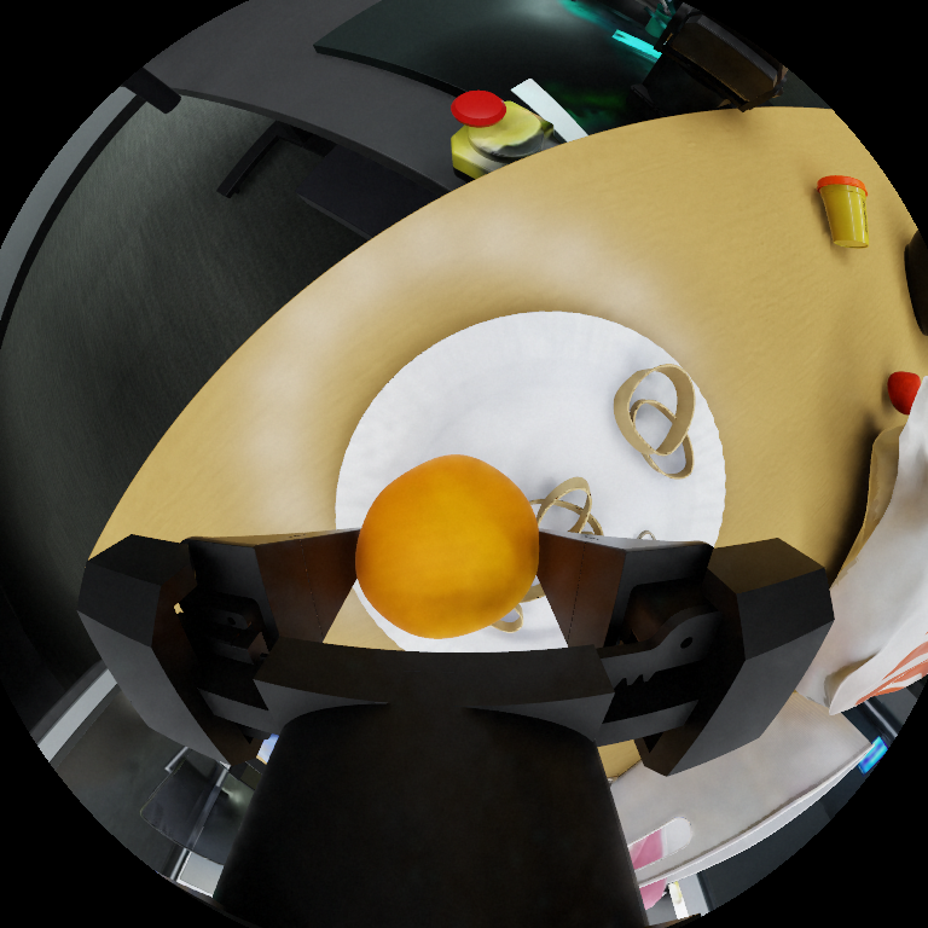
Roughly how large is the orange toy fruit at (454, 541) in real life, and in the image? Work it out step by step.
Actual size: about 6.6 cm
Edges: (381, 615), (514, 483)
Apparent size = sqrt((514 - 381)^2 + (615 - 483)^2) = 187 px
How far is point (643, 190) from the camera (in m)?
0.14
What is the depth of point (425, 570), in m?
0.10
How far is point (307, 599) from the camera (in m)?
0.09
